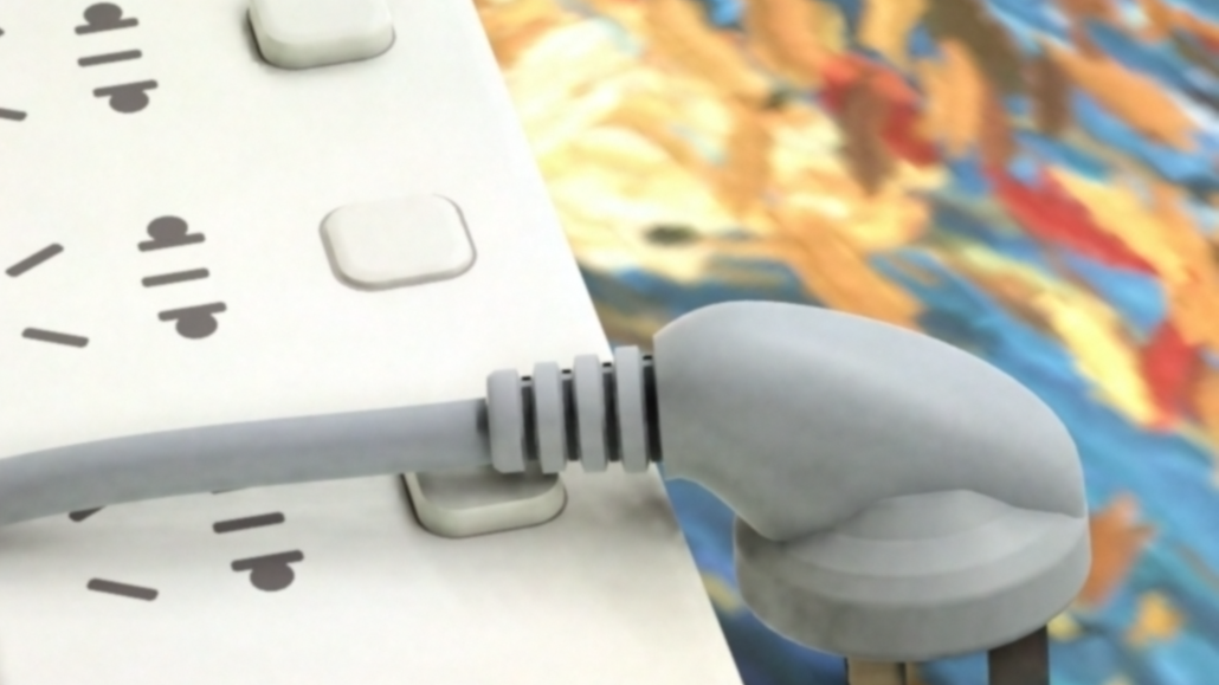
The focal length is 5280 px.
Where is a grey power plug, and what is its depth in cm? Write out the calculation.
Position in the image: (834, 464)
Edge pixels: (738, 592), (940, 340)
Apparent size = √((940 − 738)² + (592 − 340)²) = 323 px
Real size ≈ 3.3 cm
Distance from the camera = focal length × real size ÷ apparent size = 5280 × 3.3 ÷ 323 = 53.9 cm
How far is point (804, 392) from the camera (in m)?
0.520
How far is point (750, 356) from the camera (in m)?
0.521
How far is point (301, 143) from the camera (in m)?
0.585
